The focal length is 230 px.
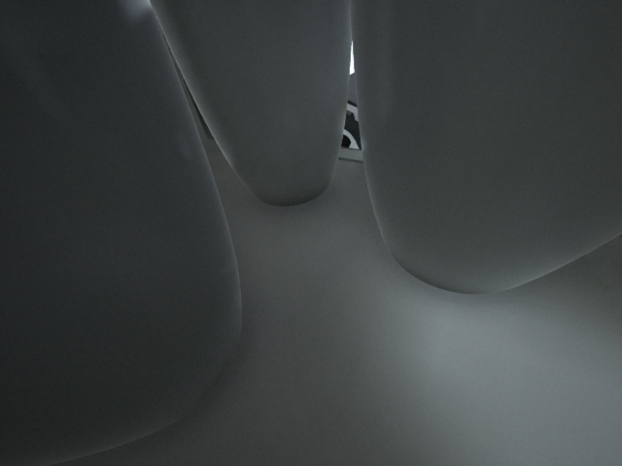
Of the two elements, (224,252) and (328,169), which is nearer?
(224,252)

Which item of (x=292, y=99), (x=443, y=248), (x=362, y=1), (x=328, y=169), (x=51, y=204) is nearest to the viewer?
(x=51, y=204)

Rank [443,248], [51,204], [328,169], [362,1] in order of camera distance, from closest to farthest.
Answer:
1. [51,204]
2. [362,1]
3. [443,248]
4. [328,169]

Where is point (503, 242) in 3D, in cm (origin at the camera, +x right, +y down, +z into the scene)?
(5.3, 0.3, 6.4)

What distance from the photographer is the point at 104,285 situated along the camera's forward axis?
3.3 cm

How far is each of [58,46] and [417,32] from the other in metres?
0.055

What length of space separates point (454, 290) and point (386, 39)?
0.305ft

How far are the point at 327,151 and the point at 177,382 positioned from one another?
0.403 feet

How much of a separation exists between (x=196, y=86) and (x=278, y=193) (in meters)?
0.067

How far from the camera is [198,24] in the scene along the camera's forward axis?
88 millimetres

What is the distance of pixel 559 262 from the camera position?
0.230ft

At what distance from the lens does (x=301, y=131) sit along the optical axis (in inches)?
4.64

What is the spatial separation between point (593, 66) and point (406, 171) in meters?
0.036

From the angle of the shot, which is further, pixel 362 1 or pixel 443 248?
pixel 443 248

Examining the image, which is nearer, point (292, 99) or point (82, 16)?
point (82, 16)

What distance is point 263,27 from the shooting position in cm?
8.7

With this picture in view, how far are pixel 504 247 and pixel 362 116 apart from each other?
0.186ft

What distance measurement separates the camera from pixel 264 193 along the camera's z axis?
0.497 ft

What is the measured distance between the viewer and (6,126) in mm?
22

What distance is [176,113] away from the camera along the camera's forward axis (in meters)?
0.043

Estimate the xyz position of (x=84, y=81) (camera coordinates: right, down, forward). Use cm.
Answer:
(-2.6, -1.7, 2.7)

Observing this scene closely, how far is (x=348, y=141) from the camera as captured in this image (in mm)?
1441

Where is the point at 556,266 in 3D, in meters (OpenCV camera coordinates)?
(0.077, 0.011, 0.074)
